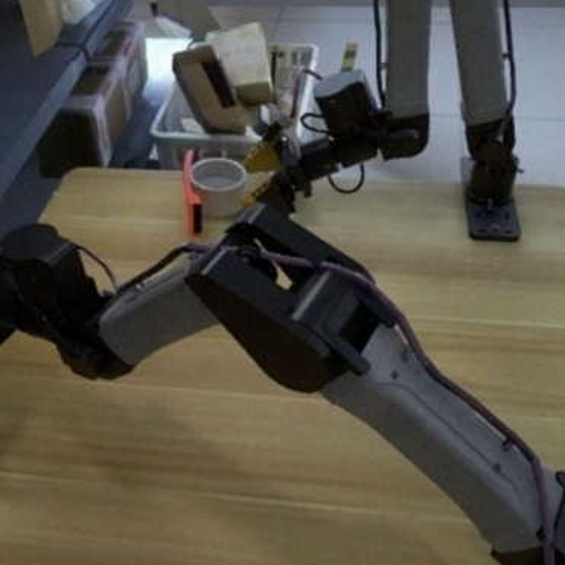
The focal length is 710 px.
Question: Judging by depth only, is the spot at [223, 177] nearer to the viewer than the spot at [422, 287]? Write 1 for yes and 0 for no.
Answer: 0

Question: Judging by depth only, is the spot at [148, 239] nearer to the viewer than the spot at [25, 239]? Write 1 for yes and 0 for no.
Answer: 0

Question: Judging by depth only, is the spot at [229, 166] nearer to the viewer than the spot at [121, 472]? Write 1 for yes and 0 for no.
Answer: 0

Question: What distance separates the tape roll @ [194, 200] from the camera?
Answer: 0.990 m

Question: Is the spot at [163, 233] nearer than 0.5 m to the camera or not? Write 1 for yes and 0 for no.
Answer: 0

